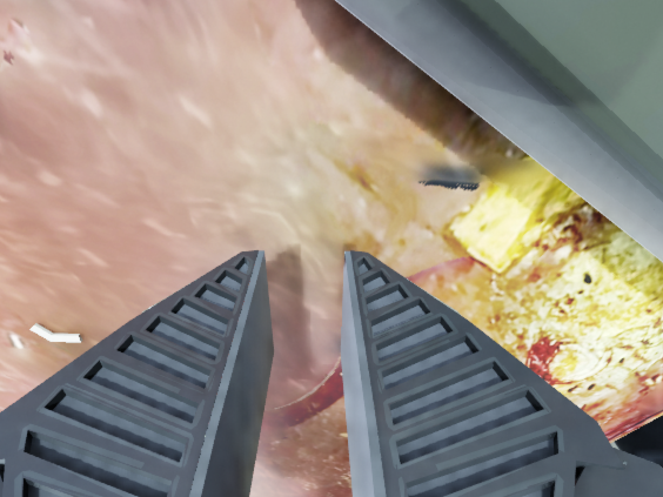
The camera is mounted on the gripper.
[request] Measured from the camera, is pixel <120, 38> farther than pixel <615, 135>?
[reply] Yes.
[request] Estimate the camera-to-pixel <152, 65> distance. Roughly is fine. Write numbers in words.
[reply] Four inches.
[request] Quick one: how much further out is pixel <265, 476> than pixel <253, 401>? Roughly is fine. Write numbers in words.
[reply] Seven inches.
